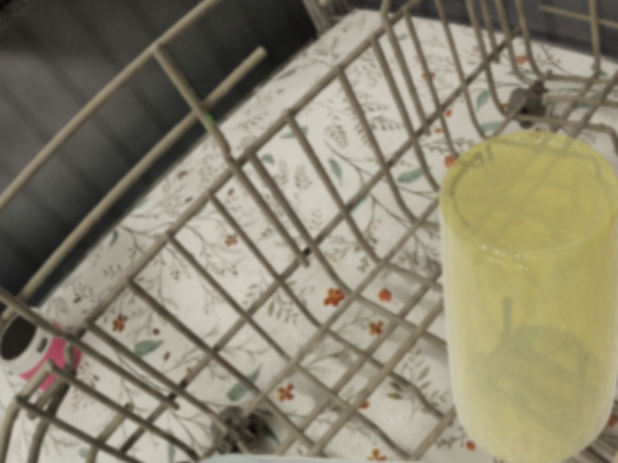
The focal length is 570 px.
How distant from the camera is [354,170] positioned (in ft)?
1.610

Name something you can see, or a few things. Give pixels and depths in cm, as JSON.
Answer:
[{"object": "metal dish rack", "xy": [233, 426], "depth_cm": 33.0}, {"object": "yellow clear cup", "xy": [512, 344], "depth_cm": 18.1}]

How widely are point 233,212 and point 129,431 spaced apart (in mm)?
218

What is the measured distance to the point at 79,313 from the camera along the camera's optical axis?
20.63 inches

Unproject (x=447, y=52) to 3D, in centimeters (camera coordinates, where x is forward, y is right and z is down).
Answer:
(55.2, 14.1, -18.6)

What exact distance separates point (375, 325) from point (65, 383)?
0.681 feet

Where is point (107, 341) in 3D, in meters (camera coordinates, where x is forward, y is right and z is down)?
(0.263, -0.100, 0.053)

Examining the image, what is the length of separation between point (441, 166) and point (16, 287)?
1.645ft

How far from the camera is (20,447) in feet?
1.457

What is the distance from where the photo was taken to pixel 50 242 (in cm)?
62.9

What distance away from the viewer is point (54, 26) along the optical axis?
1.768 feet

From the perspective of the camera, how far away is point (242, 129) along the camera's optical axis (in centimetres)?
60.4

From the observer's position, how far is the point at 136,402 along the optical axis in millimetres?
423

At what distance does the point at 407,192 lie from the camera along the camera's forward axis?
17.67 inches
